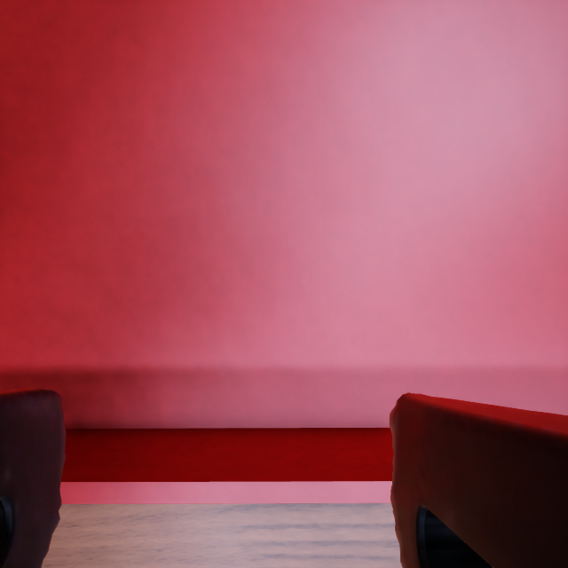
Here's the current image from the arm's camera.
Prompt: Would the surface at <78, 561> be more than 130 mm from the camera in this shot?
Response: yes

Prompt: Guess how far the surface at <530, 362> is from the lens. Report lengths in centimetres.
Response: 22.5 cm, roughly.

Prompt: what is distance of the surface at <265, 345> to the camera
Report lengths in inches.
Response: 8.8 in from the camera.

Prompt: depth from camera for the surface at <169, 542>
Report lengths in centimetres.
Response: 25.0 cm from the camera.

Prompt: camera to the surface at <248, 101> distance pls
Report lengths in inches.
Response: 8.0 in or so.

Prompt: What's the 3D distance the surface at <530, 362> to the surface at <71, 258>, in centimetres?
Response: Around 16.4 cm, point to point.

